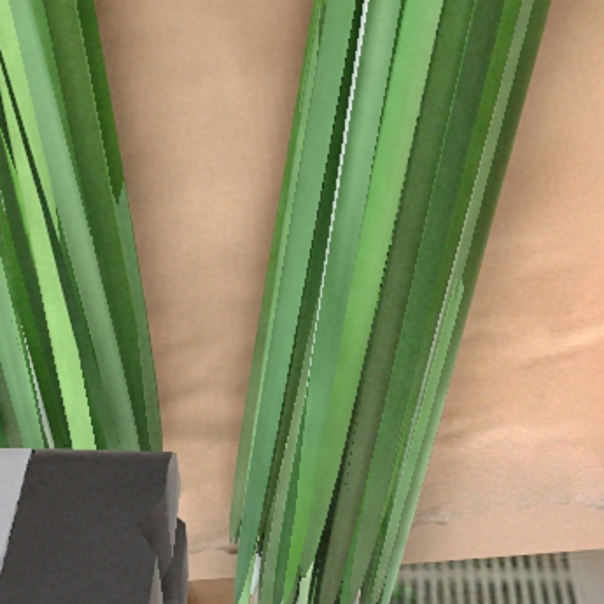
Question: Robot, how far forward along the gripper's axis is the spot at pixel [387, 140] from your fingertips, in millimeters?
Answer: 112 millimeters

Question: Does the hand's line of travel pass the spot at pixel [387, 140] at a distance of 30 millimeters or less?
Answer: no

